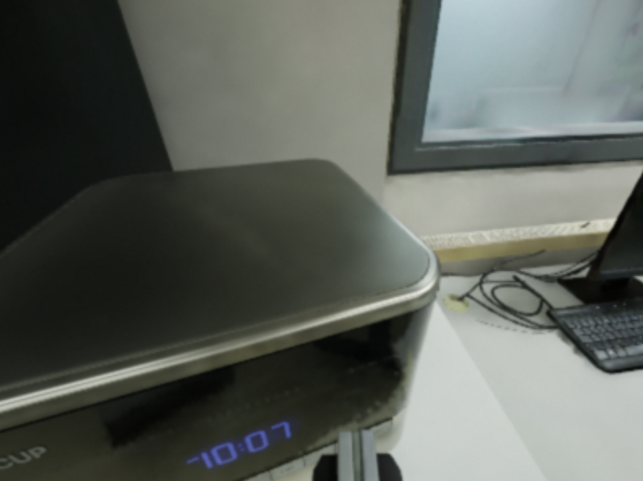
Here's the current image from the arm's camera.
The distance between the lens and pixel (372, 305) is 3.9 in.
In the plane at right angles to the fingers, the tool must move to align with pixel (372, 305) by 0.3 in to the right and 1.6 in up.
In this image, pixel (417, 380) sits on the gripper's right.
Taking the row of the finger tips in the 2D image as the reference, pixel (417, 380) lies above it.
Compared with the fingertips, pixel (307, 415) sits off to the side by 0.8 in to the left.
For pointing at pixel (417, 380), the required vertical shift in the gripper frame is down.
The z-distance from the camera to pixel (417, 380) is 17.1 in.
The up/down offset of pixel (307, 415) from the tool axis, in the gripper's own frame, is 0.6 in down.
